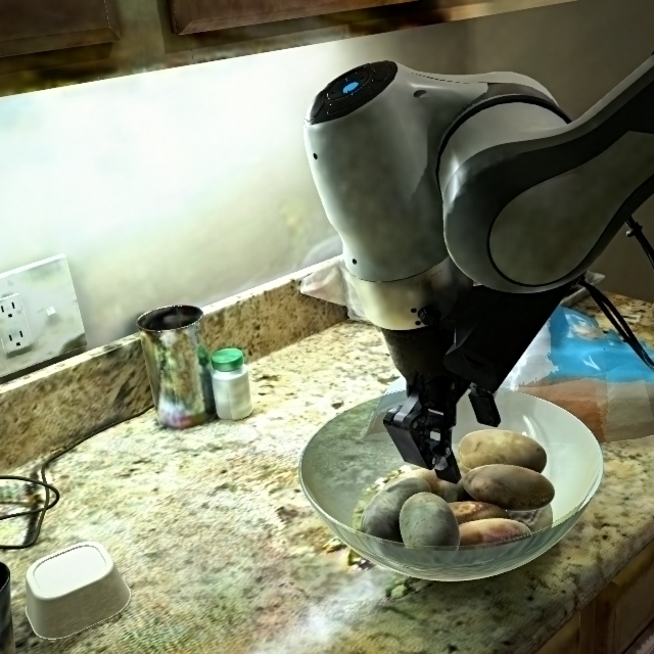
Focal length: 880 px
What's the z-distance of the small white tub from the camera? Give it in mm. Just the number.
797

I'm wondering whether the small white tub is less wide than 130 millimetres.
Yes.

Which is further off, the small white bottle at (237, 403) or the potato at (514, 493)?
small white bottle

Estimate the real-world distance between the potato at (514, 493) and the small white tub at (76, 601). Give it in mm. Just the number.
420

